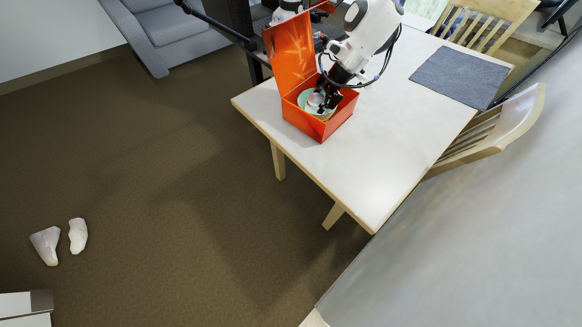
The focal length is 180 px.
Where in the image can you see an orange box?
(288, 39)

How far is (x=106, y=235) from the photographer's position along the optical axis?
1215mm

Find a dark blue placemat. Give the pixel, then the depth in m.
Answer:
(455, 70), 0.879 m

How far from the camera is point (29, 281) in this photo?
1.08m

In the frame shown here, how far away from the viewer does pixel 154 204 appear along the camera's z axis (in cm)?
132.3

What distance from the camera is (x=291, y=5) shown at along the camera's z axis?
0.89 meters

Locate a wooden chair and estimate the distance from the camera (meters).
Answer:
(510, 10), 1.040 meters

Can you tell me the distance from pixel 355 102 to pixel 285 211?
88.8 cm

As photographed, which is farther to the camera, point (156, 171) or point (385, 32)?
point (156, 171)

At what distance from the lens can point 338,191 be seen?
56.1cm

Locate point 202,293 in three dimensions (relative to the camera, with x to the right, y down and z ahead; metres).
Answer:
(-0.517, 0.761, 1.043)

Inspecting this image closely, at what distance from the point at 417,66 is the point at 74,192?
8.085ft

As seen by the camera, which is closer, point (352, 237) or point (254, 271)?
point (254, 271)

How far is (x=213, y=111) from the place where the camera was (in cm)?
182.3

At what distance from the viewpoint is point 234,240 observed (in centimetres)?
118.9

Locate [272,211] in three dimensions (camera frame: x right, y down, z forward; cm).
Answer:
(-13.6, 34.9, 128.8)

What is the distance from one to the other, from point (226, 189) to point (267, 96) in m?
0.86

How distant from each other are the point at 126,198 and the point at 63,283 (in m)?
0.55

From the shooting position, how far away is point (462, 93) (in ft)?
2.60

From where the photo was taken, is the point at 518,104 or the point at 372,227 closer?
the point at 372,227
